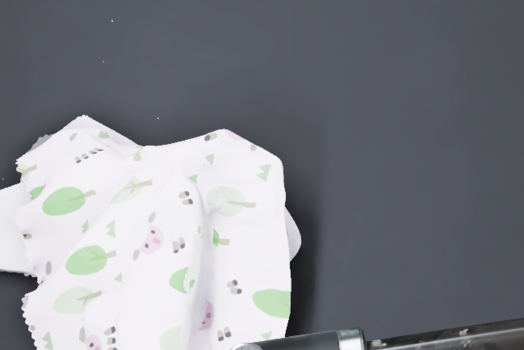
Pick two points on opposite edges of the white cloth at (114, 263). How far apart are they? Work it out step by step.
Actual size ≈ 12.9 cm
Edges: (23, 316), (283, 168)
Size in the image = sqrt((283 - 23)^2 + (316 - 168)^2) = 299 px
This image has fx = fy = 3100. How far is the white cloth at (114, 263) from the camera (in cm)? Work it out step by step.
Distance = focal length * actual size / size in the image = 3100 * 12.9 / 299 = 133.7 cm
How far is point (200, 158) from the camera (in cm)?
132.3
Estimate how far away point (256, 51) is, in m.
1.392
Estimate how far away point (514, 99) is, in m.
1.389
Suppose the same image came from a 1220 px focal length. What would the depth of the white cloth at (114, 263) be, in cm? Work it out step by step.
Distance = focal length * actual size / size in the image = 1220 * 12.9 / 299 = 52.6 cm
